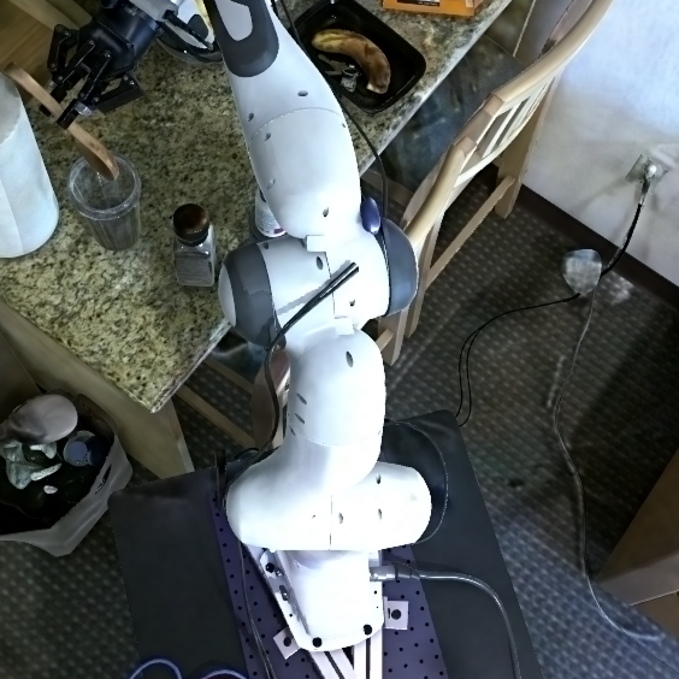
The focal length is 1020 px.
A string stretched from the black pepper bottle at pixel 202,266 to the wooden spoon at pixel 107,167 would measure 20 cm.
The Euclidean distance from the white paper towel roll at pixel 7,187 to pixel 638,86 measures 134 cm.
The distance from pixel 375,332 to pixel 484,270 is 34 cm.
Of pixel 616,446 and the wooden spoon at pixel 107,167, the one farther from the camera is pixel 616,446.
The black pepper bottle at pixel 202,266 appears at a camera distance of 150 cm.
